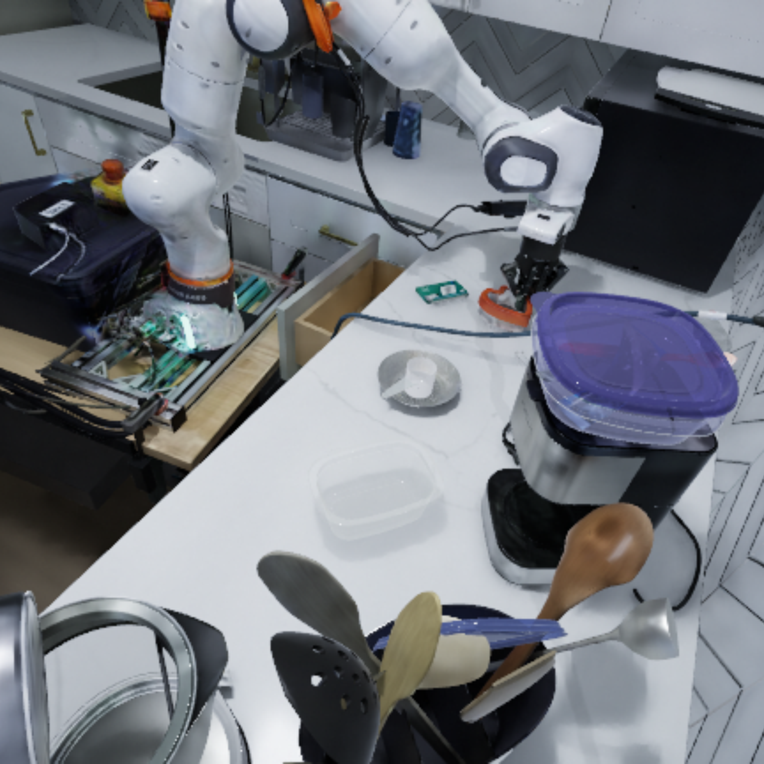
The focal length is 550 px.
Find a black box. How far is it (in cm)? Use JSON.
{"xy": [41, 211], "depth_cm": 101.0}
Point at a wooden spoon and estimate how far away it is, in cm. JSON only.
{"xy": [616, 547], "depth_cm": 44.3}
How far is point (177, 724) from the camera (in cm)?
31.2
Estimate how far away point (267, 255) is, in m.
1.696
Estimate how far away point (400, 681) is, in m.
0.361
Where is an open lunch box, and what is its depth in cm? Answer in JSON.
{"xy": [398, 492], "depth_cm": 73.0}
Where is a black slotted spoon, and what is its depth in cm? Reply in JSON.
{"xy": [310, 653], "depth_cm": 25.1}
